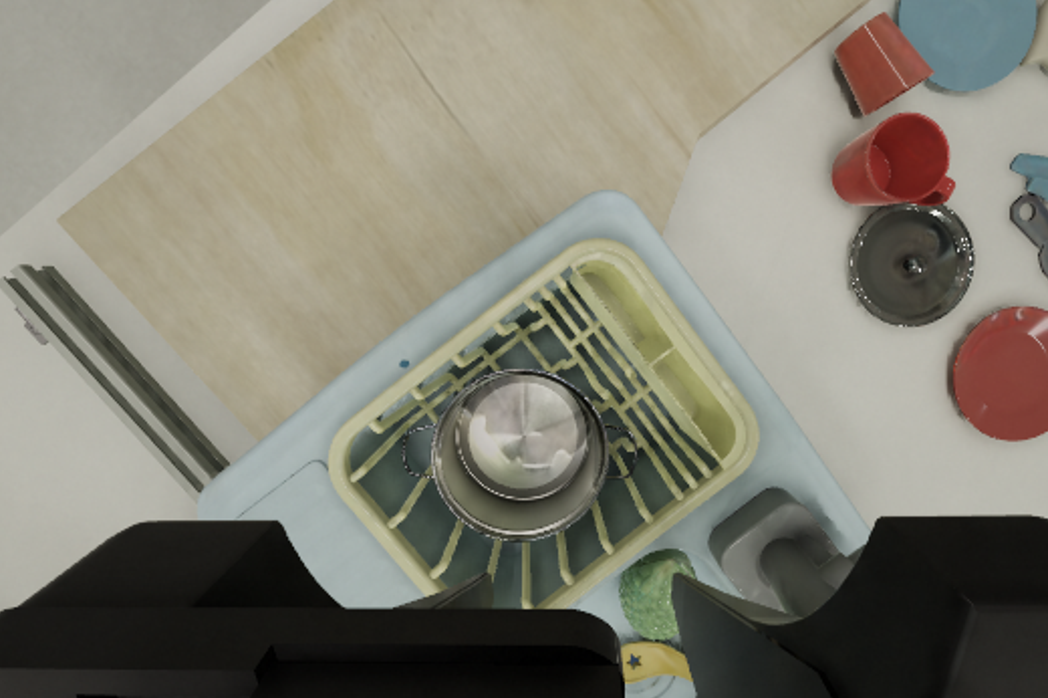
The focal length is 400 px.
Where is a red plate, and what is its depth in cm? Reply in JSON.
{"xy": [1032, 354], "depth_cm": 31.5}
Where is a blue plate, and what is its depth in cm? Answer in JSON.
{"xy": [974, 23], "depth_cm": 29.9}
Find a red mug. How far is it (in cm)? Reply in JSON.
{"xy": [903, 150], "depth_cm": 28.8}
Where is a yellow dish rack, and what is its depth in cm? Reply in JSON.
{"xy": [653, 341], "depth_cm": 22.4}
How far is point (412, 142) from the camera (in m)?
0.276
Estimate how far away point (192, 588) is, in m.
0.040
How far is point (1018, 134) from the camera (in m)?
0.308
